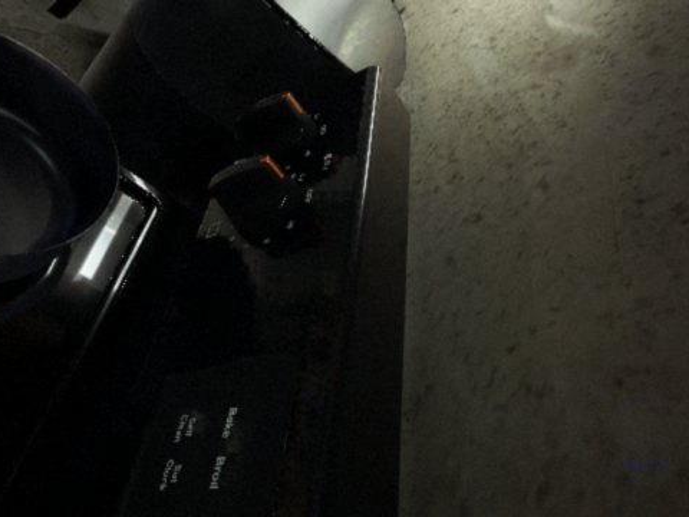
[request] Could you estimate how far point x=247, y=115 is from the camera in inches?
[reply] ~13.8 in
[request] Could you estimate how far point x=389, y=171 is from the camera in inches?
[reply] ~13.3 in
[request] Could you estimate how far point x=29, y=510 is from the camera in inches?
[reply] ~13.1 in
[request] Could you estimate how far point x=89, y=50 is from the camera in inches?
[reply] ~24.1 in
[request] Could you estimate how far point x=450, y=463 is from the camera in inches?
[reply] ~11.0 in
